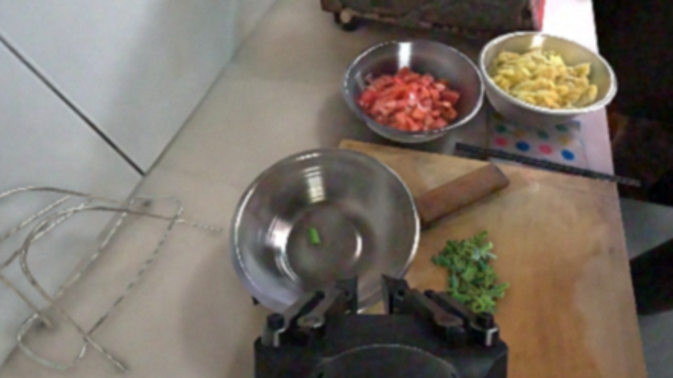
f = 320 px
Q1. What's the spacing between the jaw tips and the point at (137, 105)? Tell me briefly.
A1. Around 359 millimeters, I'd say.

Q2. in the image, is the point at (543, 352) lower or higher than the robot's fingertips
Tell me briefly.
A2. In the image, the point at (543, 352) appears lower than the robot's fingertips.

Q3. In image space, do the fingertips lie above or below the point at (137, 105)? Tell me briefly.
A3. In the frame, the fingertips are below the point at (137, 105).

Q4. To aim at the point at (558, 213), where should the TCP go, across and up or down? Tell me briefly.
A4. Roughly 206 millimeters right and 36 millimeters up.

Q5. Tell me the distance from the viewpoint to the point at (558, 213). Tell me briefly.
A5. Close to 344 millimeters.

